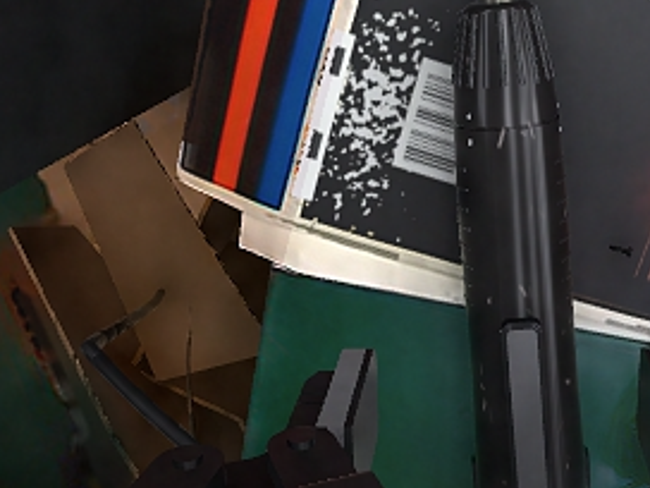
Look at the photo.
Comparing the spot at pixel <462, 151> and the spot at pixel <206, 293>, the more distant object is the spot at pixel <206, 293>.
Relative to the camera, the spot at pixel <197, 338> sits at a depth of 802 mm.
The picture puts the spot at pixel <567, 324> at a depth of 316 mm.
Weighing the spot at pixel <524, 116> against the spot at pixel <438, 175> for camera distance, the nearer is the spot at pixel <524, 116>.
